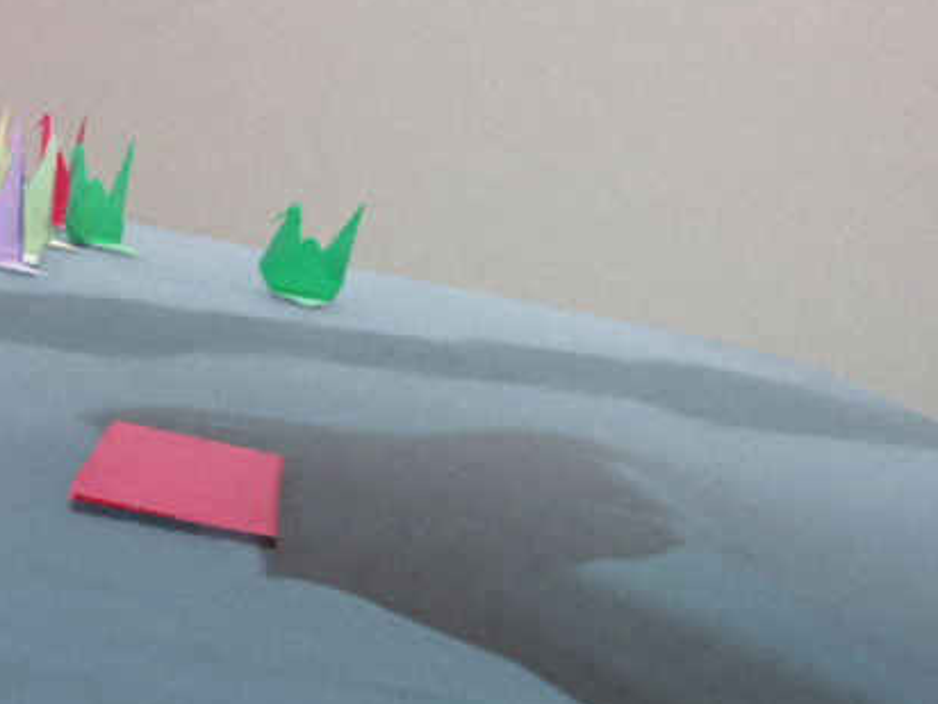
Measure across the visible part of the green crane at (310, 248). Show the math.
Real size ~ 3.2 cm
Opposite edges: (273, 239), (347, 258)
Size in pixels = sqrt((347 - 273)**2 + (258 - 239)**2) = 76 px
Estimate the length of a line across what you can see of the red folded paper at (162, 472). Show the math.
Real size ~ 3.6 cm
Opposite edges: (89, 459), (279, 495)
Size in pixels = sqrt((279 - 89)**2 + (495 - 459)**2) = 193 px
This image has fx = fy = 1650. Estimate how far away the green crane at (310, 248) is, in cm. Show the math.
Depth = focal length * real size / size in pixels = 1650 * 3.2 / 76 = 69.5 cm
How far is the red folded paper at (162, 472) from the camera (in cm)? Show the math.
Depth = focal length * real size / size in pixels = 1650 * 3.6 / 193 = 30.8 cm
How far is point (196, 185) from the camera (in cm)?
208.5
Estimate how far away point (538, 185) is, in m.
2.139
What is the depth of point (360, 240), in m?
2.128
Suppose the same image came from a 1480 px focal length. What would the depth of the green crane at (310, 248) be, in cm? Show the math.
Depth = focal length * real size / size in pixels = 1480 * 3.2 / 76 = 62.3 cm
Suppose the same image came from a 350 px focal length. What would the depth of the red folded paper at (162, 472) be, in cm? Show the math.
Depth = focal length * real size / size in pixels = 350 * 3.6 / 193 = 6.5 cm
